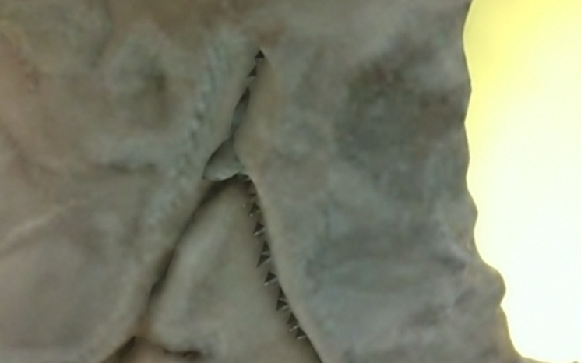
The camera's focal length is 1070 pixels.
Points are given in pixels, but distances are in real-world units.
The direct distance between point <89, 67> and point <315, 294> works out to 1.9 cm.
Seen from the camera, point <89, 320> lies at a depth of 6.4 cm.
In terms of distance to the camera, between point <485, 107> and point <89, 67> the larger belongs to point <485, 107>.
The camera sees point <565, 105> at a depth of 14.2 cm.
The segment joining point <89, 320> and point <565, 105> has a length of 9.4 cm.
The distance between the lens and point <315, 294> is 6.3 cm.
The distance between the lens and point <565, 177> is 14.7 cm.
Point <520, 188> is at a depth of 14.8 cm.
